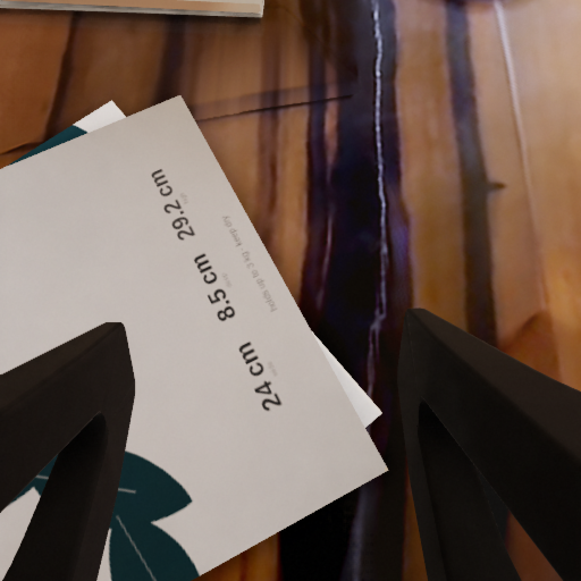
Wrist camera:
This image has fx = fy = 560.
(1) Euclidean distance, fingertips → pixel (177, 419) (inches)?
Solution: Approx. 8 inches.
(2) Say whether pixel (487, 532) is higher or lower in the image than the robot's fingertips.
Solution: Lower.
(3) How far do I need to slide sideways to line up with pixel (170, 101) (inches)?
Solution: Left by 3 inches.
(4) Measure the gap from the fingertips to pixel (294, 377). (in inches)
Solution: Approx. 8 inches.
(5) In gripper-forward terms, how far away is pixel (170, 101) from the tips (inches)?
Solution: Approx. 11 inches.
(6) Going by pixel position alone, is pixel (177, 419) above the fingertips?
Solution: No.
